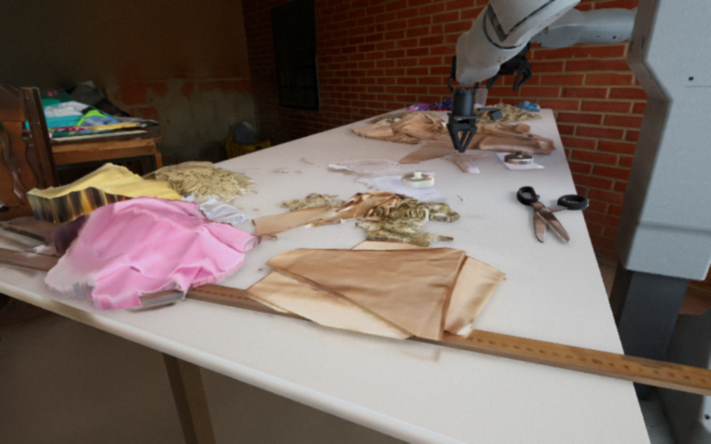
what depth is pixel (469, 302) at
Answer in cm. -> 38.8 cm
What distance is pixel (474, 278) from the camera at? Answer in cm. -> 43.5 cm
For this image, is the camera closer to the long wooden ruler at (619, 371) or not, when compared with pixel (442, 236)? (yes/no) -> yes
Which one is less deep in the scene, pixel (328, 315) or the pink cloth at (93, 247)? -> pixel (328, 315)
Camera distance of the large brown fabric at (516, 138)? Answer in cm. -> 129.7 cm
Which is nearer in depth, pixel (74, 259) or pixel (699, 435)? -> pixel (74, 259)
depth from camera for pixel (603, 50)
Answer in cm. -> 201.2 cm
